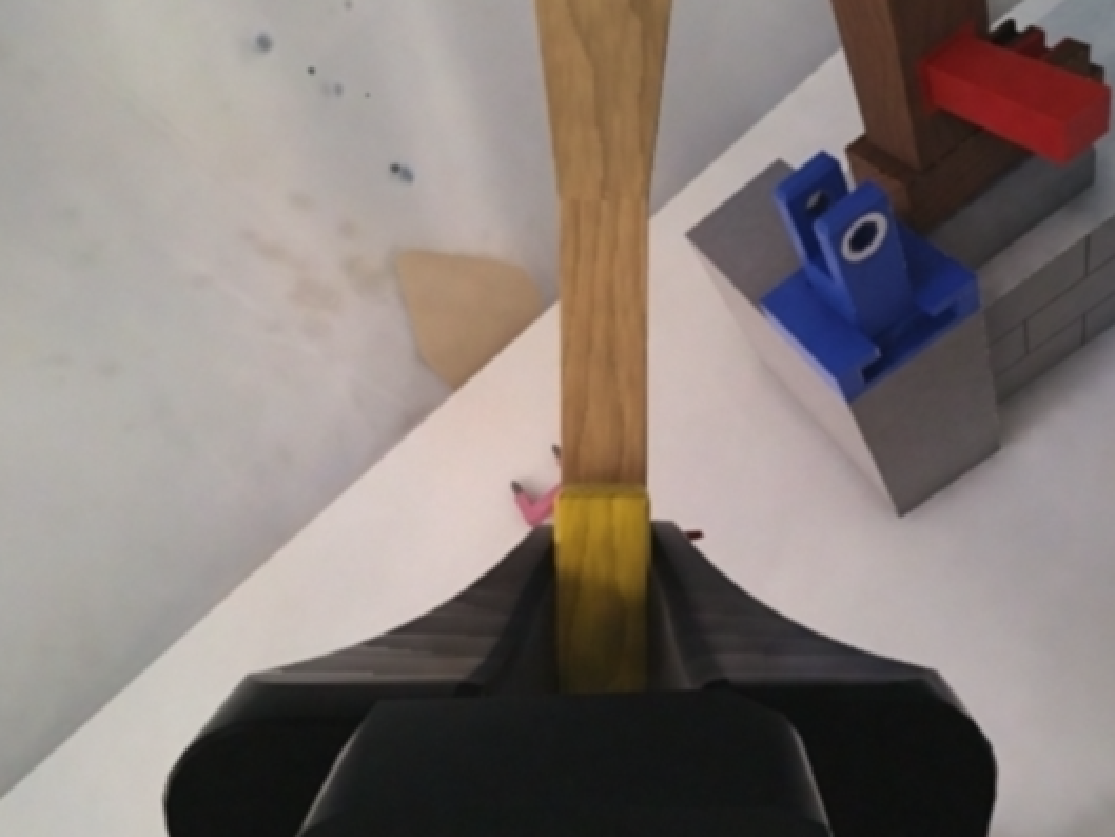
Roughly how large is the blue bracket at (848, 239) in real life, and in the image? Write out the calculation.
Real size ≈ 6.7 cm
Endpoints: (813, 156), (892, 341)
Apparent size = √((892 - 813)² + (341 - 156)²) = 201 px
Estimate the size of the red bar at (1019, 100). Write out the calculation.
Real size ≈ 5.3 cm
Endpoints: (927, 66), (1104, 132)
Apparent size = √((1104 - 927)² + (132 - 66)²) = 189 px
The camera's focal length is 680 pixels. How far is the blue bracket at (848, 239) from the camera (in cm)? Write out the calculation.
Depth = focal length × real size / apparent size = 680 × 6.7 / 201 = 22.7 cm
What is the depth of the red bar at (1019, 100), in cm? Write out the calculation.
Depth = focal length × real size / apparent size = 680 × 5.3 / 189 = 19.1 cm
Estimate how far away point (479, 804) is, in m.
0.025
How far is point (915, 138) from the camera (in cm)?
22.3
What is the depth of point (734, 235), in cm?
30.0
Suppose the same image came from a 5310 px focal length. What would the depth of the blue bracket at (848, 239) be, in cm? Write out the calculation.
Depth = focal length × real size / apparent size = 5310 × 6.7 / 201 = 177.0 cm
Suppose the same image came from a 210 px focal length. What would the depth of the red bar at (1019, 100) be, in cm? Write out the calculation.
Depth = focal length × real size / apparent size = 210 × 5.3 / 189 = 5.9 cm
